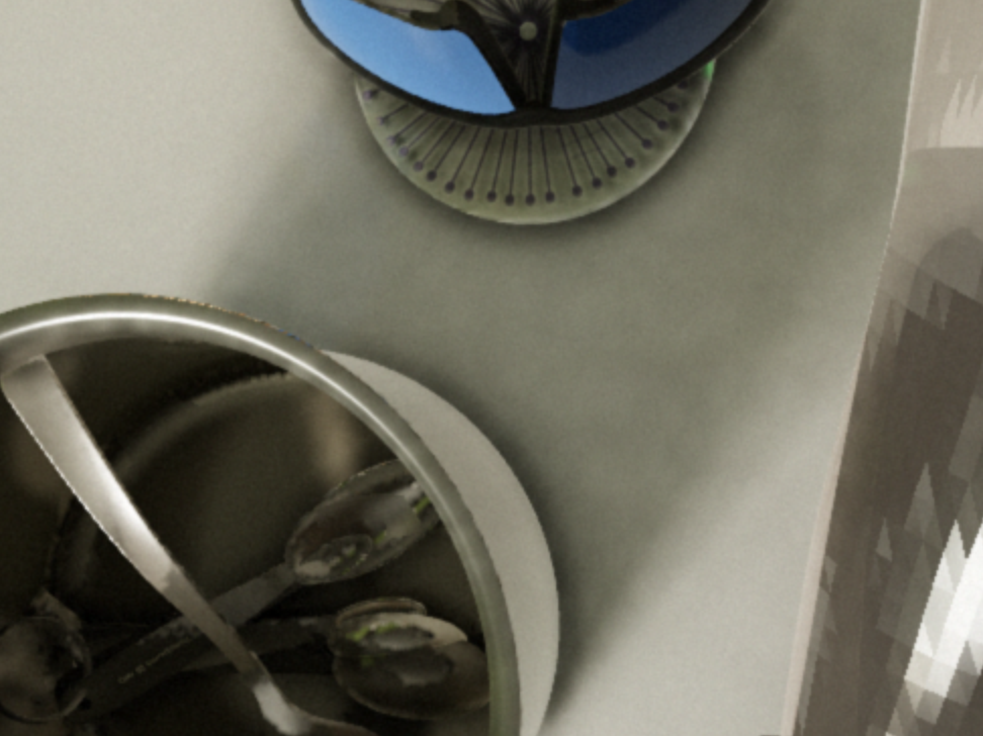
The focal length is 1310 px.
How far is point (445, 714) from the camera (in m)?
0.370
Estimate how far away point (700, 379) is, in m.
0.368
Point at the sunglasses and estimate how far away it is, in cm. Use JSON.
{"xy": [466, 87], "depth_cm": 34.0}
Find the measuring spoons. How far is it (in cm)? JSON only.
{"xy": [397, 654], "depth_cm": 36.4}
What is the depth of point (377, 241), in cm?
37.8
